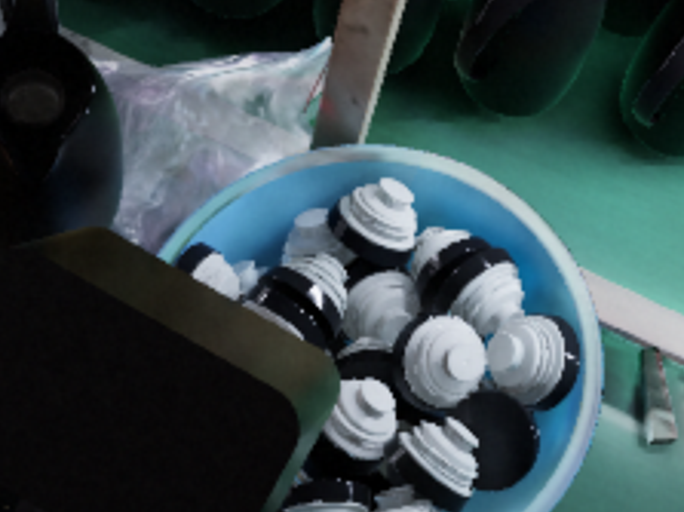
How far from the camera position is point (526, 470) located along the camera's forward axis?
3.902ft

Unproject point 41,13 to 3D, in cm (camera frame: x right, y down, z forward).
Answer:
(-19.5, -15.7, 102.3)

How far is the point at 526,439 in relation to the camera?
118.9 cm

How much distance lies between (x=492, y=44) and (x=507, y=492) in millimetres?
401

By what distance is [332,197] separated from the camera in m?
1.321

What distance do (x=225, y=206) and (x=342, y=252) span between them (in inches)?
4.09

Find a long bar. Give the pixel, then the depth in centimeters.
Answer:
(351, 96), 123.8 centimeters

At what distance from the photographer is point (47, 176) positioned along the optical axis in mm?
970

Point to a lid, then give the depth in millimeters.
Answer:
[286, 280], 1220 millimeters

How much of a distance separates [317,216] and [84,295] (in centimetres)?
84.1

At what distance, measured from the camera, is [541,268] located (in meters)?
1.259

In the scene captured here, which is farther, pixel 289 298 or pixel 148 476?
pixel 289 298

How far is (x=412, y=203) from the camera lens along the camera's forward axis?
4.325ft

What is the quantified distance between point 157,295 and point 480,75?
964 mm

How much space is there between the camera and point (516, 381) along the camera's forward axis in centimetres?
120.2

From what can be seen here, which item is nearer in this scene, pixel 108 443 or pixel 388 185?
pixel 108 443

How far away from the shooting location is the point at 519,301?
1.262 m

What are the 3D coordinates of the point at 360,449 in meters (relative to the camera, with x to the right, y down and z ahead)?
(0.014, 0.146, 1.183)

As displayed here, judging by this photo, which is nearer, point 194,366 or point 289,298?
point 194,366
